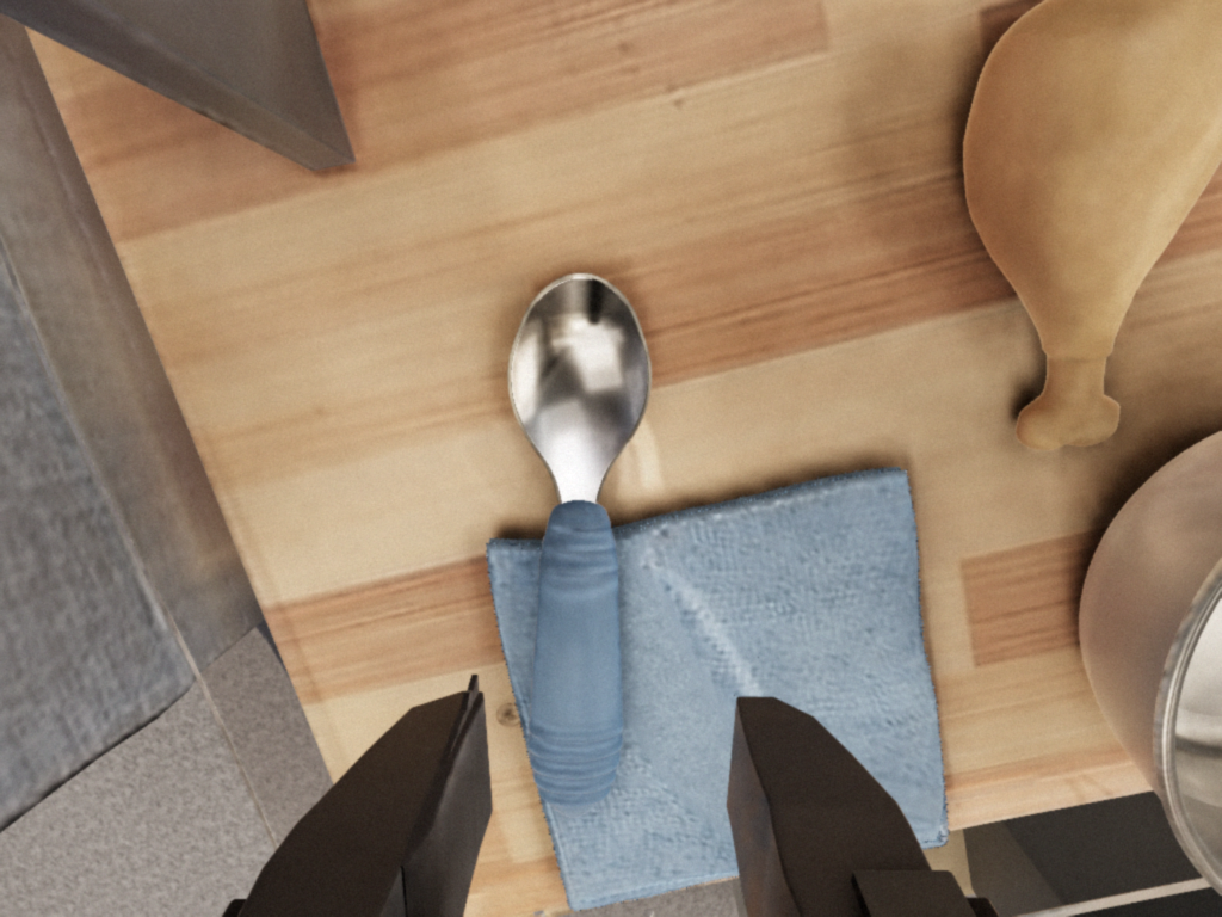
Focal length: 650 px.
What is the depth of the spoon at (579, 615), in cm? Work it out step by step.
Actual span ≈ 12.8 cm
Edges: (579, 273), (579, 816)
Span in pixels = 816 - 273 = 543 px
Distance from the camera = focal length × actual span / span in pixels = 650 × 12.8 / 543 = 15.3 cm
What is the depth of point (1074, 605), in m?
0.17
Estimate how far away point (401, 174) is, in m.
0.14
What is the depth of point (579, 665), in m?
0.15
